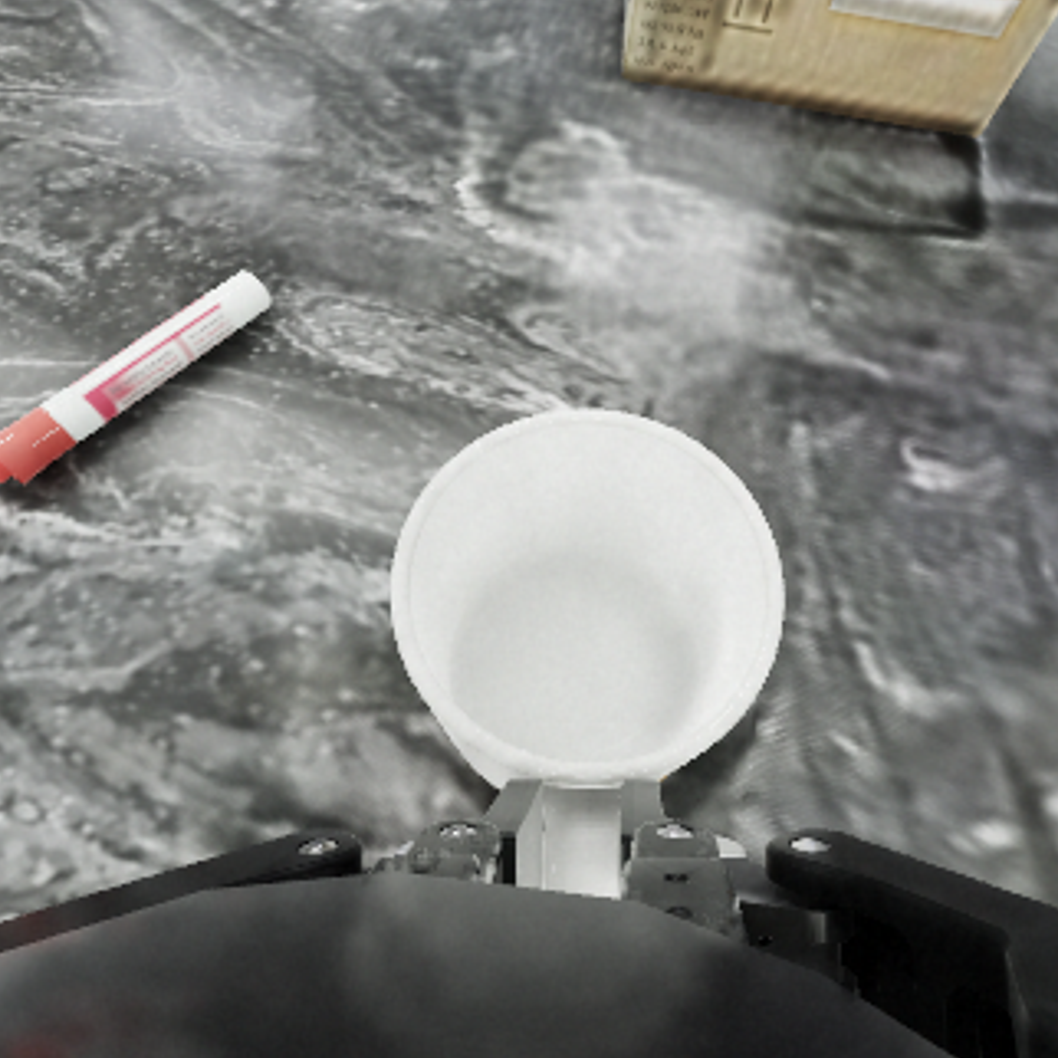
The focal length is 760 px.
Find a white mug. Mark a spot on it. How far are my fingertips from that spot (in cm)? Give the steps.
Where the fingertips would meet: pixel (580, 832), depth ≈ 15.2 cm
White mug: pixel (556, 665), depth ≈ 25.3 cm
Ahead = object depth − fingertip depth = 25.3 − 15.2 = 10.1 cm
Right of the fingertips ≈ -1.4 cm
Down from the fingertips ≈ -1.2 cm
Total distance = √(ahead² + right² + down²) = √(10.1² + (-1.4)² + (-1.2)²) = 10.3 cm
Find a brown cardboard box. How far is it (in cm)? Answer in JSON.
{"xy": [885, 18], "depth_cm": 41.3}
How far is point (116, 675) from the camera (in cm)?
25.2
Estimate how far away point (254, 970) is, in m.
0.020
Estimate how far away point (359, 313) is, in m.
0.337
